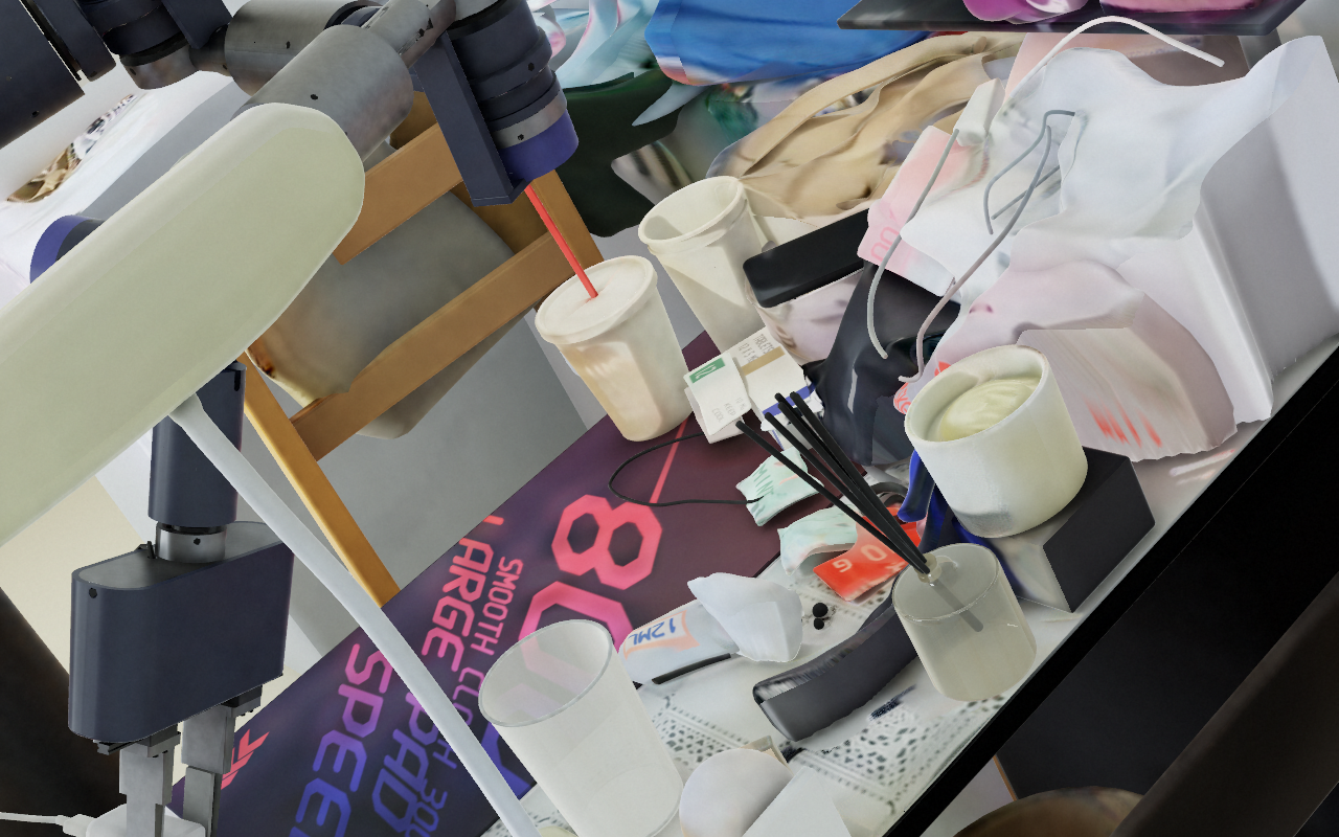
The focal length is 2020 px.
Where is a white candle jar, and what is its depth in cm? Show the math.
Pixel: (986, 404)
Opposite edges: (935, 481), (1064, 403)
Size in pixels = √((1064 - 935)² + (481 - 403)²) = 151 px
Actual size ≈ 8.7 cm
Distance from the camera = focal length · actual size / size in pixels = 2020 · 8.7 / 151 = 116.4 cm
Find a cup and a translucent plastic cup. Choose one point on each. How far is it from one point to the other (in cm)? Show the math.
Cup: at (596, 314), depth ≈ 151.0 cm
Translucent plastic cup: at (585, 707), depth ≈ 113.3 cm
Gap across the image ≈ 24.0 cm
Depth gap = 151.0 - 113.3 = 37.7 cm
Total distance = √(gap across the image² + depth gap²) = √(24.0² + 37.7²) = 44.7 cm
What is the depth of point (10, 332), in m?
0.85
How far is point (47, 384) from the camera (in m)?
0.85
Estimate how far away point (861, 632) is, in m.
1.20
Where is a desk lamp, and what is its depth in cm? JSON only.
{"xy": [207, 275], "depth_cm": 89.5}
